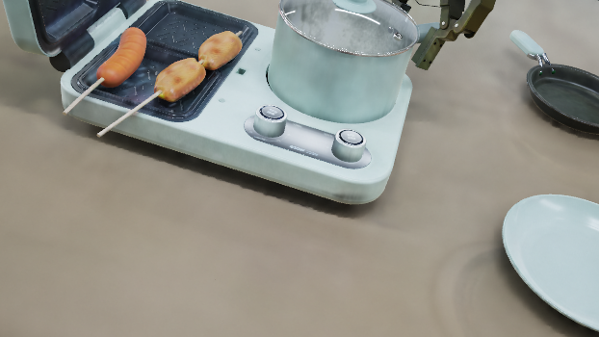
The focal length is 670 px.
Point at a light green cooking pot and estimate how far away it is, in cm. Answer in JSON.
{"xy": [322, 93], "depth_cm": 71.4}
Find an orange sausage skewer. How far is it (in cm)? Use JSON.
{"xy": [130, 38], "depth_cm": 73.4}
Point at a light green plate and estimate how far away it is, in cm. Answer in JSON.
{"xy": [561, 256], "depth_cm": 71.4}
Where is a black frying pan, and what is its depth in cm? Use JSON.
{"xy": [553, 92], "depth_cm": 100.5}
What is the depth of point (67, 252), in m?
0.584
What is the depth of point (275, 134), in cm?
68.4
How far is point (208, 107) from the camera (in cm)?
70.4
